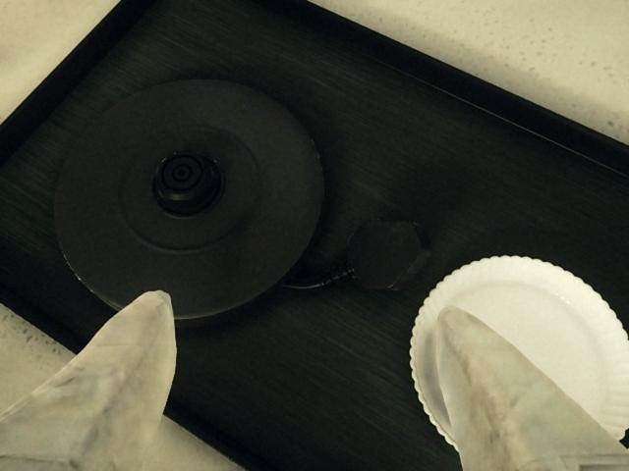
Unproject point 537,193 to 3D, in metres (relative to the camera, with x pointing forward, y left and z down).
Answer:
(0.310, -0.121, -0.023)

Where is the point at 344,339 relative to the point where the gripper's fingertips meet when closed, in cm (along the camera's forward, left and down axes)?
(15.4, -1.7, 3.2)

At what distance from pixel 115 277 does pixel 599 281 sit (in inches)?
9.55

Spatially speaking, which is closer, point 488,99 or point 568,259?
point 568,259

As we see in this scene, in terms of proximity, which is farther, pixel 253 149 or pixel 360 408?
pixel 253 149

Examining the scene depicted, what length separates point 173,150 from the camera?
0.303 m

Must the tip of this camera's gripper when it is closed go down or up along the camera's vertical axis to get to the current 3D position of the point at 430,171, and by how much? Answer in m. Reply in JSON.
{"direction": "up", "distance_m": 0.055}

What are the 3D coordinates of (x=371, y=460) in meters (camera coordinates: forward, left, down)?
(0.259, -0.026, 0.103)

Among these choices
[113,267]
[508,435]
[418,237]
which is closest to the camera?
[508,435]

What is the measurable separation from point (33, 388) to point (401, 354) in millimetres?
181

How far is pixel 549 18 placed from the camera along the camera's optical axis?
1.196ft

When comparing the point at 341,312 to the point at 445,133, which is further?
the point at 445,133

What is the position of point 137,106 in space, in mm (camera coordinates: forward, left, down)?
(317, 99, -72)

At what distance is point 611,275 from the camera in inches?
11.48

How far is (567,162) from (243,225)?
0.602ft

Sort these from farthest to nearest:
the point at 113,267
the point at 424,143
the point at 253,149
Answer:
the point at 424,143
the point at 253,149
the point at 113,267

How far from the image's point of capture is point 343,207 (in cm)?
30.9

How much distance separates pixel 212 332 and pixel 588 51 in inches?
11.14

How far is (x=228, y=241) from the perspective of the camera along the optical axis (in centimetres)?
28.3

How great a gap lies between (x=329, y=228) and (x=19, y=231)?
0.551 feet

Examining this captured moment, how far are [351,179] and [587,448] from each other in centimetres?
25.3

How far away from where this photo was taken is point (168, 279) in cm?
27.6

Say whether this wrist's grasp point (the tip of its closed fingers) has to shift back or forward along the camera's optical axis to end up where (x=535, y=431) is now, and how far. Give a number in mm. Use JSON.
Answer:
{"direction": "back", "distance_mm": 54}

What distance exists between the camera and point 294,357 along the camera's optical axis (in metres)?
0.278

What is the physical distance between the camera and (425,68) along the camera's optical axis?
1.096 ft

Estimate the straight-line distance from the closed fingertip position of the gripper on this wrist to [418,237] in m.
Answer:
0.139

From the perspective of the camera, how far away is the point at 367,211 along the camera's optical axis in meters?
0.308
